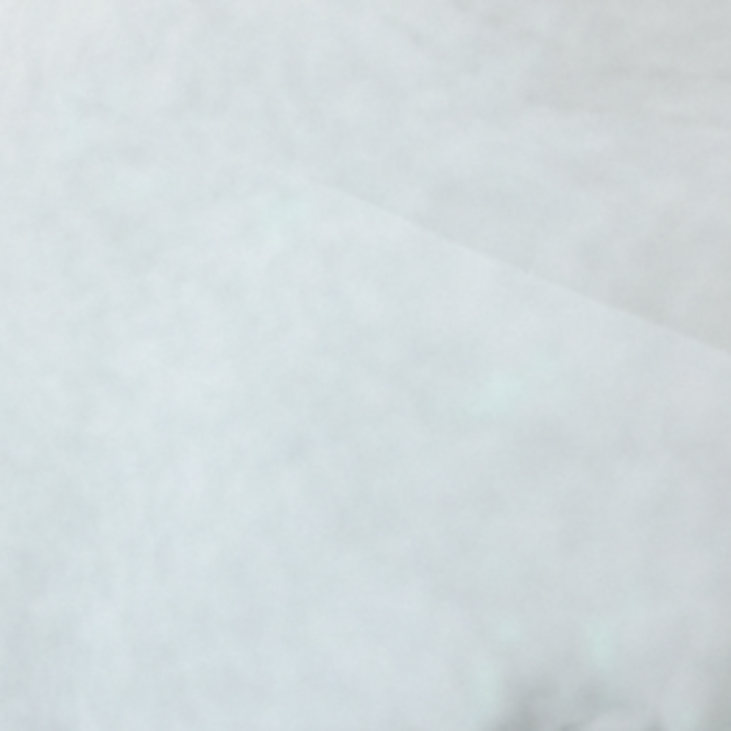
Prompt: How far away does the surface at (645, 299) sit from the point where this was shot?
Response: 7.6cm

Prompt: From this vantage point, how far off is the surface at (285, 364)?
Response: 8.8cm

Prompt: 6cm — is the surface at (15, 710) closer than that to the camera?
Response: no

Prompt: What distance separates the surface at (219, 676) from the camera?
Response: 7.8cm

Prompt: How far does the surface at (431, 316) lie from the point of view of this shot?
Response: 8.2cm

